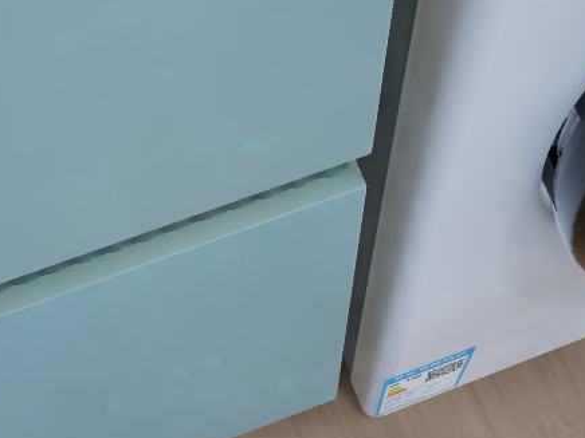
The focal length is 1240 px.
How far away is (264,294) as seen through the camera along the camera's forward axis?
60.1cm

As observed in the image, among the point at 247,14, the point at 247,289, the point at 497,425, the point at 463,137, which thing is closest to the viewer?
the point at 247,14

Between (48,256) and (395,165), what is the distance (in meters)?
0.17

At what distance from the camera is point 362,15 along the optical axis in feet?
1.28

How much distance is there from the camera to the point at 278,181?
48.3 cm

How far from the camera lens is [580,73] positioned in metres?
0.46

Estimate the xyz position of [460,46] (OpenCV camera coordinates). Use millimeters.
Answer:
(57, -58, 418)

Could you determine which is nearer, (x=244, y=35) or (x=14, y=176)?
(x=244, y=35)

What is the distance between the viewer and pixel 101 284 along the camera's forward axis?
511 millimetres

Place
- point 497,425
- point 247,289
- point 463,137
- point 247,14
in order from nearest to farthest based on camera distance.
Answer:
point 247,14 < point 463,137 < point 247,289 < point 497,425

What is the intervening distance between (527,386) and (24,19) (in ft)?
2.28

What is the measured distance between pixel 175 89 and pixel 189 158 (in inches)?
2.05

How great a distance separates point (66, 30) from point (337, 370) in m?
0.49

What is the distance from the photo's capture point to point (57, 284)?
19.94 inches

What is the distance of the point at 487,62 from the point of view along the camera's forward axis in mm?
425

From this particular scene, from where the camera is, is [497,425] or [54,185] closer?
[54,185]

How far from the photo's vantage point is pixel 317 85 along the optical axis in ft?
1.38

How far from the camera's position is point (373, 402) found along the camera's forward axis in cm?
88.1

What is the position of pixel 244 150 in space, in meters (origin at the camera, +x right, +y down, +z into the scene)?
(-0.017, -0.025, 0.446)

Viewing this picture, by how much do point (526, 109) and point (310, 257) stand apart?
0.14 m

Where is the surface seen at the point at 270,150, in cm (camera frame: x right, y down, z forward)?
(-0.8, -2.5, 45.4)

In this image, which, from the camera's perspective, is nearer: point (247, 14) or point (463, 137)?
point (247, 14)

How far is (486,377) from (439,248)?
1.240 ft
